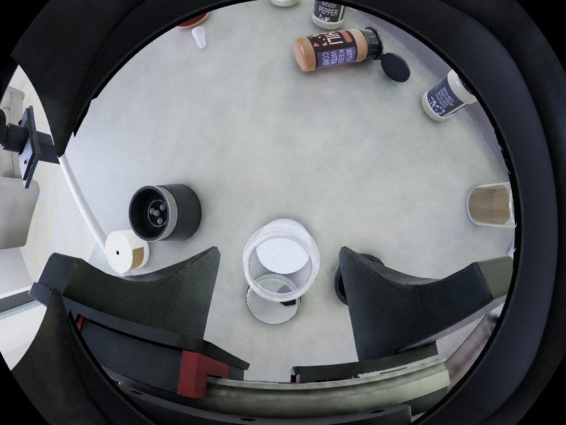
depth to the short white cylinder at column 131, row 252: 7 inches.
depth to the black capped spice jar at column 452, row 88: 6 inches.
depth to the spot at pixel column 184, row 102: 9 inches.
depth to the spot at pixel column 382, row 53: 7 inches.
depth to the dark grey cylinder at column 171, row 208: 7 inches.
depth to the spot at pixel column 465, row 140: 8 inches.
